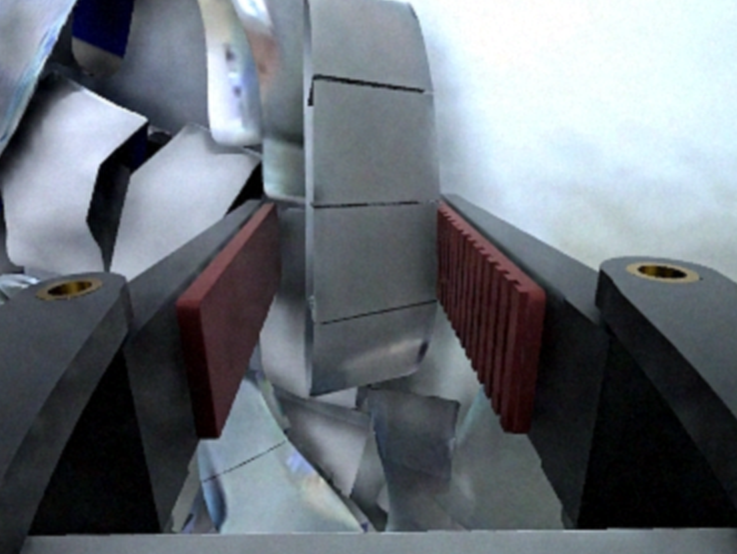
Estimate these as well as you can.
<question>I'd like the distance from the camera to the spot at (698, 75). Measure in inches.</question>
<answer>4 in.</answer>
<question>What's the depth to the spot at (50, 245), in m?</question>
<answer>0.12 m.</answer>
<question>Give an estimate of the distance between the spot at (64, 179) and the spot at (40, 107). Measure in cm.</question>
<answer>2 cm.</answer>
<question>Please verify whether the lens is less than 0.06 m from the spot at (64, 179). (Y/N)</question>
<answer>N.</answer>
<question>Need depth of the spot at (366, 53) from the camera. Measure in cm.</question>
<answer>9 cm.</answer>
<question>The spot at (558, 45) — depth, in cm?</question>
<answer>12 cm.</answer>
